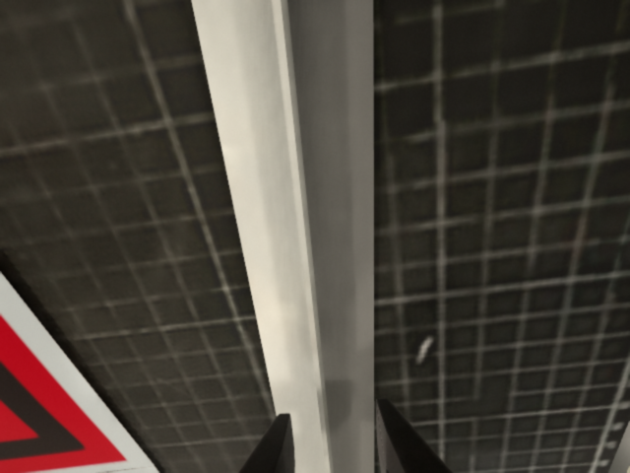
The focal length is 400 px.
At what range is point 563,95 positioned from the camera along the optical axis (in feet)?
0.238

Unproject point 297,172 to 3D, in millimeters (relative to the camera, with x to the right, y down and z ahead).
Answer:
(-3, -10, 66)

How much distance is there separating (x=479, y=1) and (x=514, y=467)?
14.1cm

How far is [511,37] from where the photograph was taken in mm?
68

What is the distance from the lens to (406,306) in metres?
0.099

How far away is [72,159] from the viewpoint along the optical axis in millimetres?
80

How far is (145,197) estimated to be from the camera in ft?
0.277

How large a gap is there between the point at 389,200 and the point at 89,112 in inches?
2.39

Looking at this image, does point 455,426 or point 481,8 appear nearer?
point 481,8

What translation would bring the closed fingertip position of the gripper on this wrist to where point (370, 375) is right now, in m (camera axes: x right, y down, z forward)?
(0.010, -0.009, 0.008)

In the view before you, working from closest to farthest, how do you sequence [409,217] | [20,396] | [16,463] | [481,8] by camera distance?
[481,8] → [409,217] → [20,396] → [16,463]

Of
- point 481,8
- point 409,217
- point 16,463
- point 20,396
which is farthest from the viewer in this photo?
point 16,463

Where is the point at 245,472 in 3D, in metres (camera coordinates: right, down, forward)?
(-0.013, 0.043, 0.072)

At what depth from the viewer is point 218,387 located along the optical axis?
11.6 cm

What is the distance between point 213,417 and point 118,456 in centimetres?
3.8

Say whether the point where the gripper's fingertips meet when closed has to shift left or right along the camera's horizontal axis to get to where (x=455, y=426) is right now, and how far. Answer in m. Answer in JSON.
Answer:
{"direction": "right", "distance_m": 0.038}

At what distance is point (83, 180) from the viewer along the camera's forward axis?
0.083 metres

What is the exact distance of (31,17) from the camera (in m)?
0.067

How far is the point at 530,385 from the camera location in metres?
0.113

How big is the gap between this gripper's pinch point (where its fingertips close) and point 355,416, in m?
0.020

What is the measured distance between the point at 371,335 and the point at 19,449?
12.2 cm

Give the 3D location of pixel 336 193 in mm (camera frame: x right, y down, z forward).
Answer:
(4, -9, 81)

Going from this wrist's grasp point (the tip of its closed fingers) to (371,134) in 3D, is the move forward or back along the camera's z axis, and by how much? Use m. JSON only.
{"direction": "back", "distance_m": 0.026}

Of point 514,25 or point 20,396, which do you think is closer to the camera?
point 514,25

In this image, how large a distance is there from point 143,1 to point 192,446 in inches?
4.97

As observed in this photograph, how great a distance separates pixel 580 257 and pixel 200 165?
3.38 inches

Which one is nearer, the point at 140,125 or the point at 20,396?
the point at 140,125
